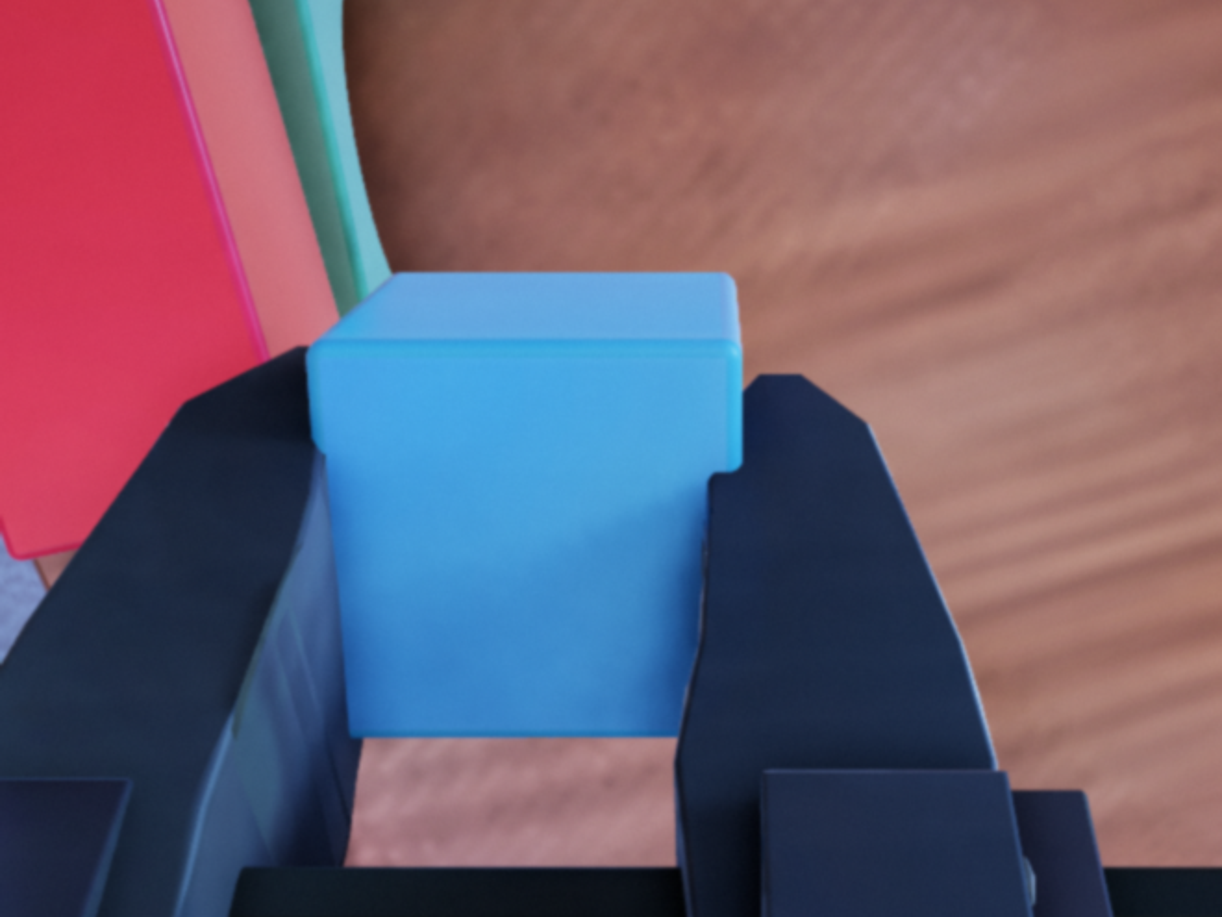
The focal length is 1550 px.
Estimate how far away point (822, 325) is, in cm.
20.4
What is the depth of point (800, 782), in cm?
8.3
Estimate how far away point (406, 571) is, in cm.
10.7
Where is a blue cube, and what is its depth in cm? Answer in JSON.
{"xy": [450, 497], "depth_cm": 10.6}
